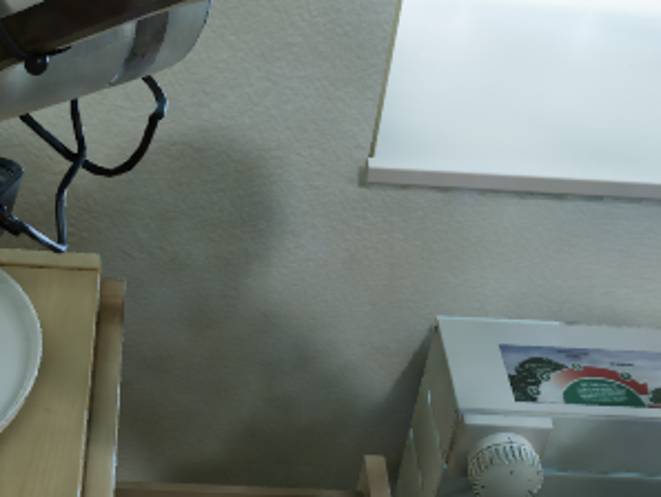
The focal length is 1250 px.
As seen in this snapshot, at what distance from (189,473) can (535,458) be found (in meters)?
0.381

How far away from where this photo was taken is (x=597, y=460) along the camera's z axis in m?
1.120

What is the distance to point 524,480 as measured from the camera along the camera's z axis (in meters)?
1.061

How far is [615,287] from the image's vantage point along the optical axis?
1.166 meters

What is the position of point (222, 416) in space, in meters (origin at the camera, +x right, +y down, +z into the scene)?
(-0.106, 0.165, 1.221)

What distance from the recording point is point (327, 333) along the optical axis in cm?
116.9

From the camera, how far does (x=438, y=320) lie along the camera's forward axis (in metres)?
1.162

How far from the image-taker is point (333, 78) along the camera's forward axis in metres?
1.009

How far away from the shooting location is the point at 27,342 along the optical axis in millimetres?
861

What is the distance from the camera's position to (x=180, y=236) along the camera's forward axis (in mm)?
1087

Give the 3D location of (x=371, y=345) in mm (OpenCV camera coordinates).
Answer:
(38, 91, 1182)

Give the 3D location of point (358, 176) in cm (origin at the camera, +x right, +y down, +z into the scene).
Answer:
(2.3, -6.1, 106.7)

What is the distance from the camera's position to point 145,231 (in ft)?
3.544
